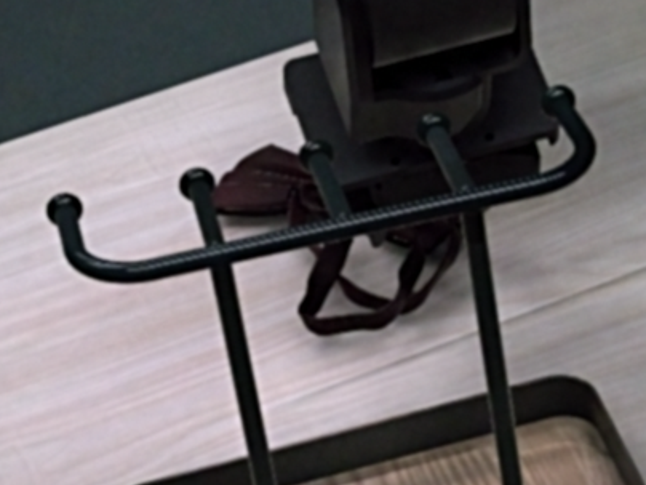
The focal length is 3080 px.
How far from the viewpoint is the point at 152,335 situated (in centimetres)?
135.1

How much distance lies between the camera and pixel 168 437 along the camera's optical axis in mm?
1291

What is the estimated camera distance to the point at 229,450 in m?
1.278

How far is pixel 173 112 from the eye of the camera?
1495 mm

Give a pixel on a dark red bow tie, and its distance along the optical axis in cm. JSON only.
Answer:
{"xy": [413, 240], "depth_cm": 136.0}

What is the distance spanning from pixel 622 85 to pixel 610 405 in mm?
240

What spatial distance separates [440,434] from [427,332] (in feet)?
0.296

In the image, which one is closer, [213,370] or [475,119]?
[475,119]

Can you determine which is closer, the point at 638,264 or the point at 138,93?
the point at 638,264

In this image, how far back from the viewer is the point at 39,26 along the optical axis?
2883 mm

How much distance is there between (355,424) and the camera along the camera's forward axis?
128.0cm

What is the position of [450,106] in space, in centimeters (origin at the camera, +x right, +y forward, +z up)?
(5.0, 120.5, 5.3)

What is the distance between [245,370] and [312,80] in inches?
8.38

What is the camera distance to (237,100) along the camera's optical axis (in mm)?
1496

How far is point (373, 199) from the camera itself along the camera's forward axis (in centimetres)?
126.4

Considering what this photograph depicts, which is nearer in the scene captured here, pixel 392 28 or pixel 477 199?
pixel 477 199

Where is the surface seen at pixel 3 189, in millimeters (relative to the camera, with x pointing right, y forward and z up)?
(-151, 1462, 25)

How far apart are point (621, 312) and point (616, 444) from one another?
119mm
